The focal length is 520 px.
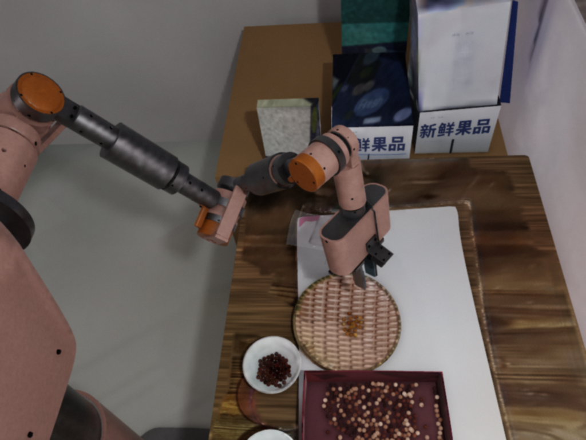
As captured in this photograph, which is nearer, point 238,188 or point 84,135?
point 84,135

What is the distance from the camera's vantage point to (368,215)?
2.715ft

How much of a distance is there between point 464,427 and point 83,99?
210.2 cm

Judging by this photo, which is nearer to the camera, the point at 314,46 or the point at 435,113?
the point at 435,113

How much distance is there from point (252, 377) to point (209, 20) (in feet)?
4.851

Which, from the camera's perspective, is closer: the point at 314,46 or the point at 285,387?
the point at 285,387

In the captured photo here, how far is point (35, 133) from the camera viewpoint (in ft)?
2.588

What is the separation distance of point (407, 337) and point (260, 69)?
1.070 m

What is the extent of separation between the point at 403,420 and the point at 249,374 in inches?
11.60

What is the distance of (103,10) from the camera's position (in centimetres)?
199.2

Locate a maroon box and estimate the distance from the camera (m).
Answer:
(309, 431), 0.943 m

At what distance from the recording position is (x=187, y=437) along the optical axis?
1663 millimetres

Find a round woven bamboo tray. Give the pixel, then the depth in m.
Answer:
(326, 348), 1.029 m

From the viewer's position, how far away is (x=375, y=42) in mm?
1490

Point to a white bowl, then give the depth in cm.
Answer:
(255, 350), 102.3 cm

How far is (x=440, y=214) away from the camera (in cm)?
118.8

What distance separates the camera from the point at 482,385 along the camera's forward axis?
0.967m

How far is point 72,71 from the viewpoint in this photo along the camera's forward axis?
223.3 cm

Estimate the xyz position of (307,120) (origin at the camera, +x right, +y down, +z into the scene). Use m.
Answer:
(0.035, -0.248, 1.302)

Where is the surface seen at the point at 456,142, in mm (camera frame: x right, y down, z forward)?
(441, -207, 1408)
